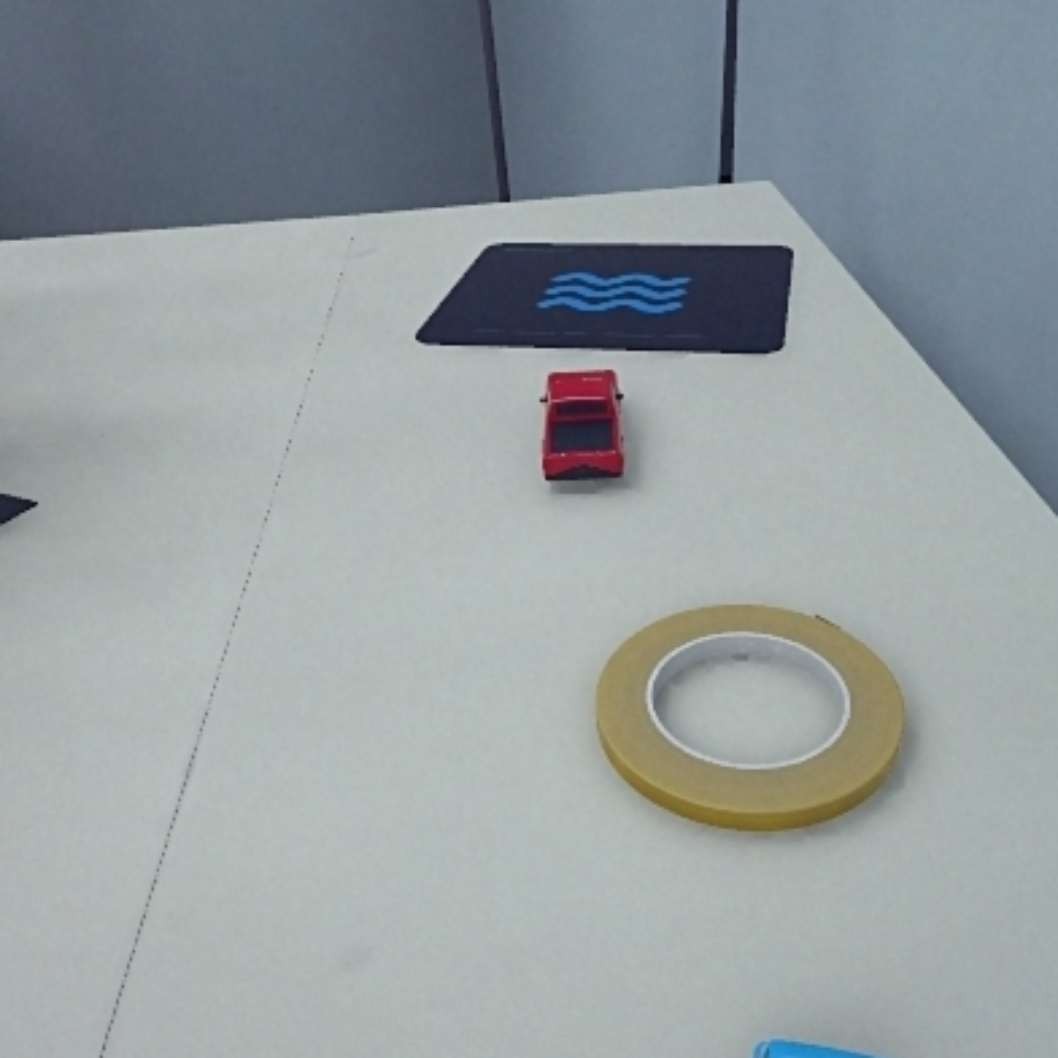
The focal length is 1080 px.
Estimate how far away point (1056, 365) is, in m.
0.735
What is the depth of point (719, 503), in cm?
55.6
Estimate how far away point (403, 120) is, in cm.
218.5
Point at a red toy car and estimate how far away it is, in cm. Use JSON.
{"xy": [576, 406], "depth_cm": 59.6}
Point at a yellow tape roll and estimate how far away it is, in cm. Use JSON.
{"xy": [659, 775], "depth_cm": 38.4}
